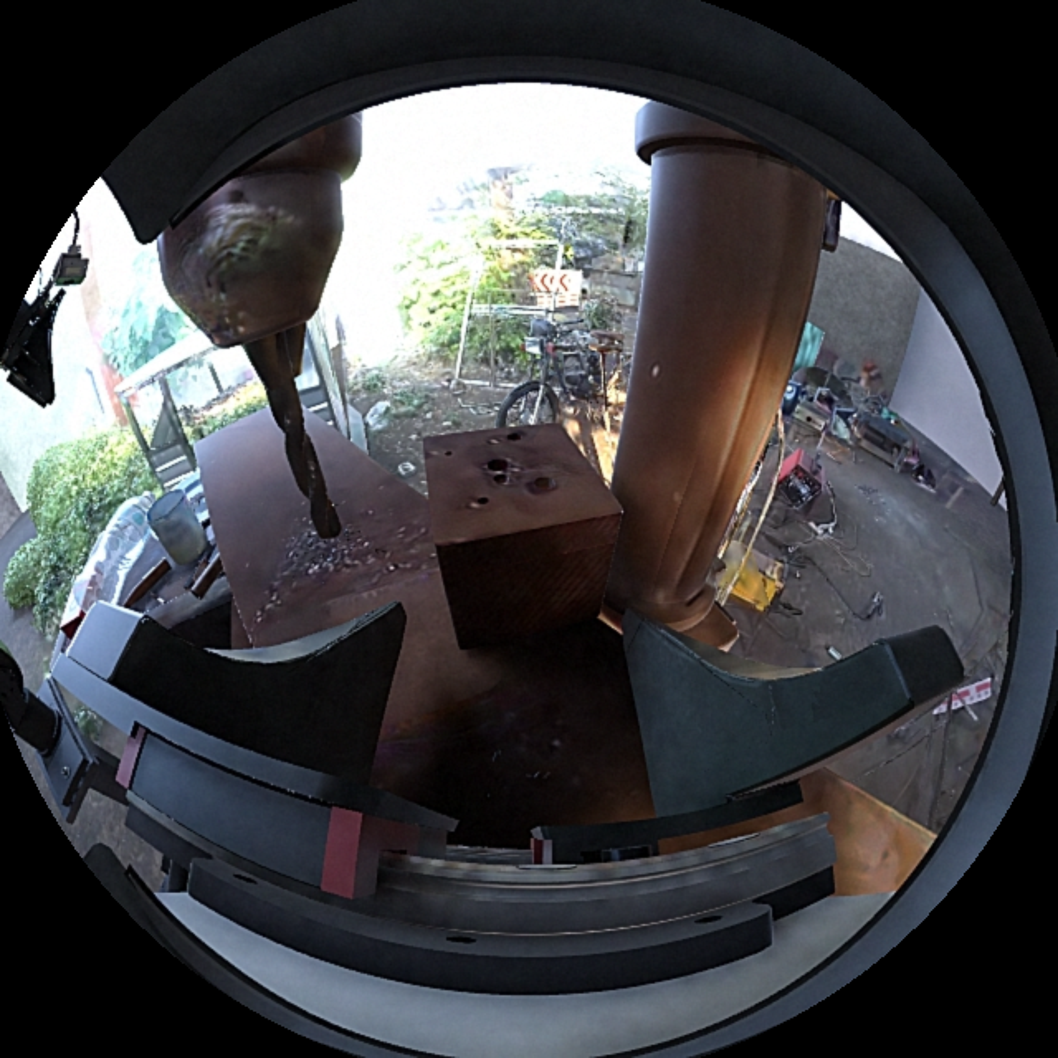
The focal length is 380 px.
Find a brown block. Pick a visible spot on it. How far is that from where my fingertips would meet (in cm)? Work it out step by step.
Where the fingertips would meet: at (512, 602), depth: about 14.0 cm
Brown block: at (508, 518), depth: about 12.5 cm
Ahead = object depth - fingertip depth = 12.5 - 14.0 = -1.5 cm
Right of the fingertips: about -0.1 cm
Down from the fingertips: about -3.1 cm
Distance = sqrt(ahead^2 + right^2 + down^2) = sqrt((-1.5)^2 + (-0.1)^2 + (-3.1)^2) = 3.4 cm
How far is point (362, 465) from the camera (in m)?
0.255
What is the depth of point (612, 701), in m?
0.137
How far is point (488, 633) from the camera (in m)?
0.150
